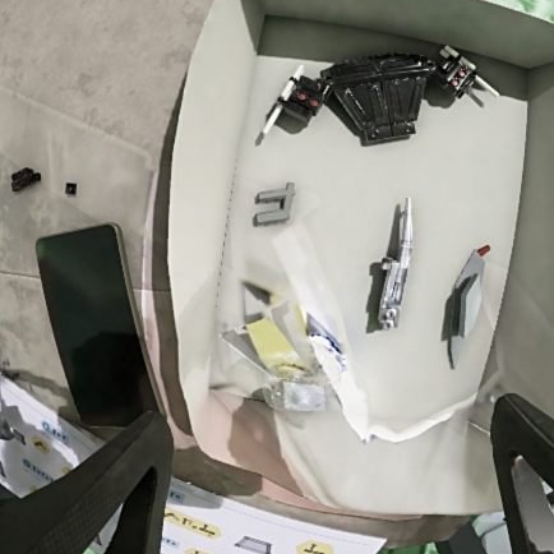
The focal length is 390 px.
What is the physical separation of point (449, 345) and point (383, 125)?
153 millimetres

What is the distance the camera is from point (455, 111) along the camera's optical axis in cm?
21.9

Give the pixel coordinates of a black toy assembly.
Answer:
[306,89]

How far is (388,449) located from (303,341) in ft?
0.32

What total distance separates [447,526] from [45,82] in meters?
0.49

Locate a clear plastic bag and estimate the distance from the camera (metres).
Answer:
(294,368), 0.235 metres

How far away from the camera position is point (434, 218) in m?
0.23

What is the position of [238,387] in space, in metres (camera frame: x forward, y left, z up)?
(0.260, 0.027, -0.076)

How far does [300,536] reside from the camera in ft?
0.91

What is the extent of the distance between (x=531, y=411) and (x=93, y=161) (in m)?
0.28

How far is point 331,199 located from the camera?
235 millimetres

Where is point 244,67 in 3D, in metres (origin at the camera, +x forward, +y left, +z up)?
(0.214, 0.022, 0.128)

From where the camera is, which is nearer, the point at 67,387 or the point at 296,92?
the point at 296,92

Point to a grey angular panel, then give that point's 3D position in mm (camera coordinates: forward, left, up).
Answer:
[474,280], at (222, -123, -6)

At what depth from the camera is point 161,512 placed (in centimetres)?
8.9

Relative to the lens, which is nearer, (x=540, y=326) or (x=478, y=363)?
(x=540, y=326)

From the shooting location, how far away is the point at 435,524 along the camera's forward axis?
10.65 inches

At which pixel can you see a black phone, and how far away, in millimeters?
[96,358], 261 millimeters

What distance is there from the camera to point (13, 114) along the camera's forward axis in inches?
9.78

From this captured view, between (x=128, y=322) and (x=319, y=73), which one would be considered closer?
(x=319, y=73)

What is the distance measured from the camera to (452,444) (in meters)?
0.24
